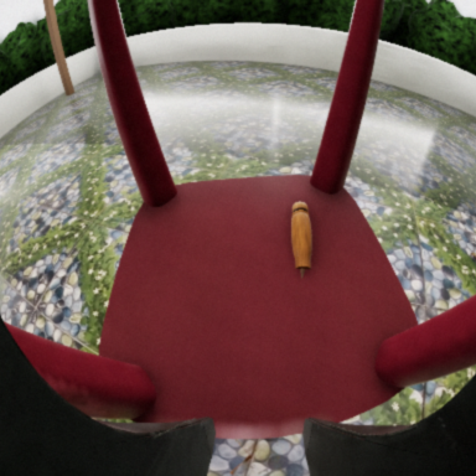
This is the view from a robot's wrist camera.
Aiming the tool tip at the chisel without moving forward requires 3.6 centimetres to the right and 5.0 centimetres up.
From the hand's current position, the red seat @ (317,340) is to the right.
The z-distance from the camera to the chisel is 24.9 centimetres.
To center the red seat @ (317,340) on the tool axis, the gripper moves 4.6 centimetres to the right and 2.1 centimetres down.
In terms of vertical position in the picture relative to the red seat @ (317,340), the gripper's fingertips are further down.
